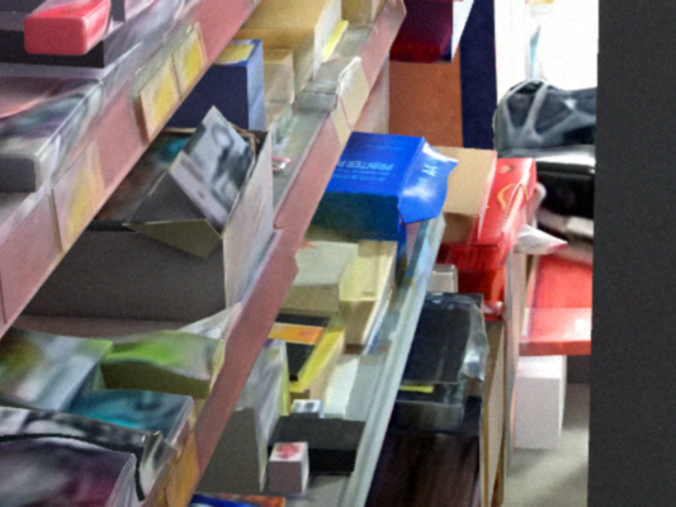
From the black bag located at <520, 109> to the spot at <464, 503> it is 1.13 m.
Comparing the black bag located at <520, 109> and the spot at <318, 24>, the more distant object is the black bag located at <520, 109>.
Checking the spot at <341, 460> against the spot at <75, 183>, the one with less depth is the spot at <75, 183>.
